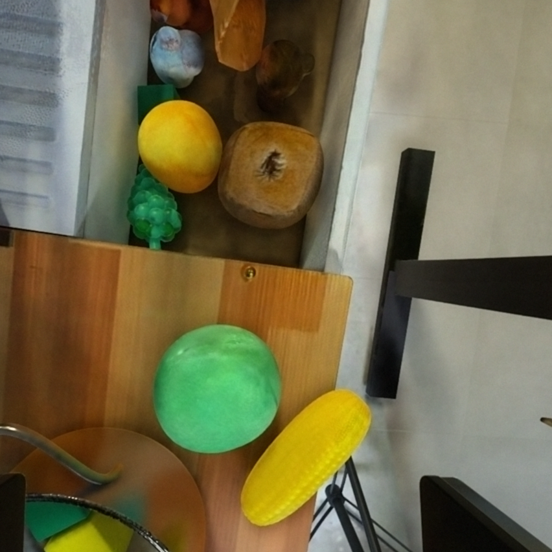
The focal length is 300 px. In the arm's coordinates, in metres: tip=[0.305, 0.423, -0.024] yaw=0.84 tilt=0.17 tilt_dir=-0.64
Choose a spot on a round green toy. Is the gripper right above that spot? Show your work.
Round green toy: pixel (240, 389)
Going straight down, the gripper lands at: (228, 409)
Offset right in the picture ≈ 0.005 m
Offset up in the picture ≈ 0.008 m
Picture right, in the arm's axes = (cos(yaw), sin(yaw)) = (cos(0.84), sin(0.84)) = (0.667, 0.745)
Picture up, in the arm's axes = (-sin(yaw), cos(yaw)) = (-0.745, 0.667)
Move = offset right × picture right + offset up × picture up = 0.005 × (0.667, 0.745) + 0.008 × (-0.745, 0.667) = (-0.003, 0.009) m
Goal = tip + move = (0.305, 0.423) + (-0.003, 0.009) = (0.302, 0.432) m
Length of the move = √((-0.003)² + 0.009²) = 0.009 m
Lined up (within 0.02 m)? 0.009 < 0.02, so yes
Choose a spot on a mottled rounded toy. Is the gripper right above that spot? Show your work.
Mottled rounded toy: pixel (290, 71)
Going straight down, the gripper lands at: (228, 409)
Offset right in the picture ≈ 0.041 m
Offset up in the picture ≈ 0.188 m
Picture right, in the arm's axes = (cos(yaw), sin(yaw)) = (cos(0.84), sin(0.84)) = (0.667, 0.745)
Picture up, in the arm's axes = (-sin(yaw), cos(yaw)) = (-0.745, 0.667)
Move = offset right × picture right + offset up × picture up = 0.041 × (0.667, 0.745) + 0.188 × (-0.745, 0.667) = (-0.113, 0.156) m
Goal = tip + move = (0.305, 0.423) + (-0.113, 0.156) = (0.192, 0.579) m
Length of the move = √((-0.113)² + 0.156²) = 0.193 m
Lined up (within 0.02 m)? 0.193 ≥ 0.02, so no
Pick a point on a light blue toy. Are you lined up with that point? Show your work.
Light blue toy: pixel (183, 47)
Going straight down, the gripper lands at: (228, 409)
Offset right in the picture ≈ -0.034 m
Offset up in the picture ≈ 0.212 m
Picture right, in the arm's axes = (cos(yaw), sin(yaw)) = (cos(0.84), sin(0.84)) = (0.667, 0.745)
Picture up, in the arm's axes = (-sin(yaw), cos(yaw)) = (-0.745, 0.667)
Move = offset right × picture right + offset up × picture up = -0.034 × (0.667, 0.745) + 0.212 × (-0.745, 0.667) = (-0.181, 0.116) m
Goal = tip + move = (0.305, 0.423) + (-0.181, 0.116) = (0.124, 0.539) m
Length of the move = √((-0.181)² + 0.116²) = 0.215 m
Lined up (within 0.02 m)? 0.215 ≥ 0.02, so no
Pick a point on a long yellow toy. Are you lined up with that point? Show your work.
Long yellow toy: pixel (320, 458)
Going straight down, the gripper lands at: (228, 409)
Offset right in the picture ≈ 0.046 m
Offset up in the picture ≈ -0.041 m
Picture right, in the arm's axes = (cos(yaw), sin(yaw)) = (cos(0.84), sin(0.84)) = (0.667, 0.745)
Picture up, in the arm's axes = (-sin(yaw), cos(yaw)) = (-0.745, 0.667)
Move = offset right × picture right + offset up × picture up = 0.046 × (0.667, 0.745) + (-0.041) × (-0.745, 0.667) = (0.061, 0.007) m
Goal = tip + move = (0.305, 0.423) + (0.061, 0.007) = (0.366, 0.430) m
Length of the move = √(0.061² + 0.007²) = 0.061 m
Lined up (within 0.02 m)? 0.061 ≥ 0.02, so no
